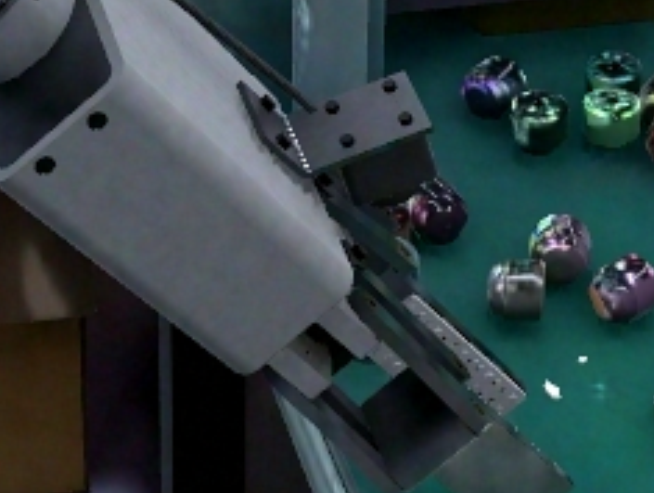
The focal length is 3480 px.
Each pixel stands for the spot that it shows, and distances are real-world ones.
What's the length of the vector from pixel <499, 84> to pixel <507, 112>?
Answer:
14 millimeters
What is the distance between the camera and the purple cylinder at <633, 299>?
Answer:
1064 millimeters
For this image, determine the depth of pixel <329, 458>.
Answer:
1025 millimeters
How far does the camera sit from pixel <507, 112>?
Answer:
1168 millimeters
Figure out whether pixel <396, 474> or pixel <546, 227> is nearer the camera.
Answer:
Pixel <396, 474>
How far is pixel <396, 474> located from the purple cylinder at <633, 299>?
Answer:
180 millimeters
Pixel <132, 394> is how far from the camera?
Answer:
2252 millimeters
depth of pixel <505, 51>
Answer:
1203 millimeters
